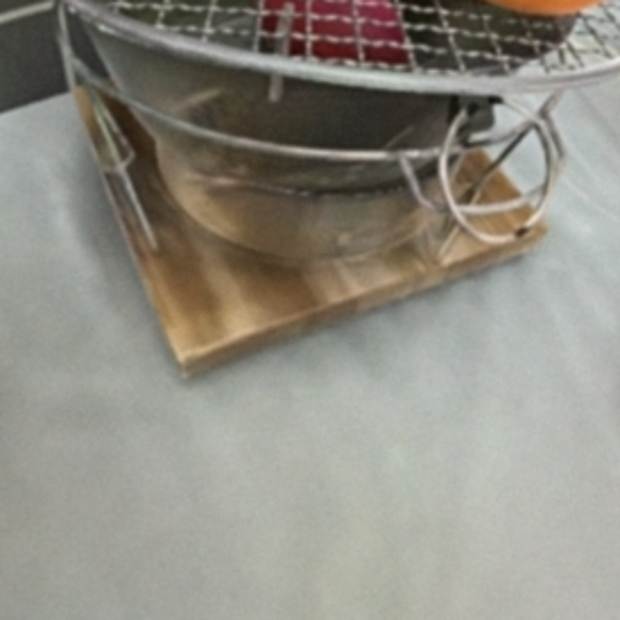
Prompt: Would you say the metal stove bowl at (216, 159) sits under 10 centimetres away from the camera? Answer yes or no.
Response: no

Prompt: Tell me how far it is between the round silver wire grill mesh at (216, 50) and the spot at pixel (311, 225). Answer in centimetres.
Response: 12 centimetres

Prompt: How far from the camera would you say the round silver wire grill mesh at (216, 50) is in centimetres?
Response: 15 centimetres

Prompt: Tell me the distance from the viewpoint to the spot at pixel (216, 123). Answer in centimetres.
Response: 22 centimetres

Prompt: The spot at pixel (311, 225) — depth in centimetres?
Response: 27 centimetres

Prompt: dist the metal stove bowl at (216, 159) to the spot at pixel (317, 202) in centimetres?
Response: 5 centimetres

